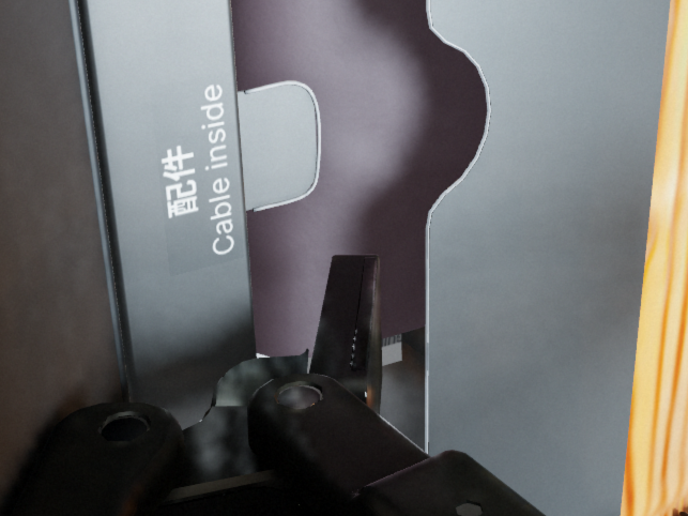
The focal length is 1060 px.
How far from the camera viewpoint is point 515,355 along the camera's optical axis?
181mm

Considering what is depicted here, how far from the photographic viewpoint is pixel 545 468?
196mm

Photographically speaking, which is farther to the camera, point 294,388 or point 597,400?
point 597,400

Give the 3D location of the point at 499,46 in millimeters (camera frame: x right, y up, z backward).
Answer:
(23, 31, -156)

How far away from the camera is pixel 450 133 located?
177 mm

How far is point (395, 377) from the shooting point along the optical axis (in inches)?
8.80

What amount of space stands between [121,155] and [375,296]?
0.038 meters

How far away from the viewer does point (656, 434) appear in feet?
0.998

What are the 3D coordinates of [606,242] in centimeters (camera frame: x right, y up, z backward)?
(4.5, 0.3, -18.3)

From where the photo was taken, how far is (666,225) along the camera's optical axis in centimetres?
27.4

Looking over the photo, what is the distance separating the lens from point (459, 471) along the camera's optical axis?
9.6 cm

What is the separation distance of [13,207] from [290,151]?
0.161 feet

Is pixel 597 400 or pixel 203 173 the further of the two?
pixel 597 400

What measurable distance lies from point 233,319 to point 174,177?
24mm

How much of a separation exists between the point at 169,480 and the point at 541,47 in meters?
0.089

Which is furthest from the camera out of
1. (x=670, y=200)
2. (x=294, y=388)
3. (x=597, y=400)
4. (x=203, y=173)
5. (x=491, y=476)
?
(x=670, y=200)

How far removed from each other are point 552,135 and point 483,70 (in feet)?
0.063

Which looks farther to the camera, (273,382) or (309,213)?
(309,213)

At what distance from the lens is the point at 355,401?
0.115 meters

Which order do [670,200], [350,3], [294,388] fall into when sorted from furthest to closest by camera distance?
[670,200] > [350,3] > [294,388]

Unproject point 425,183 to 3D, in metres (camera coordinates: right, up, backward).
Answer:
(0.014, 0.013, -0.179)

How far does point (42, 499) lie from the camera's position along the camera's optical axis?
0.332ft
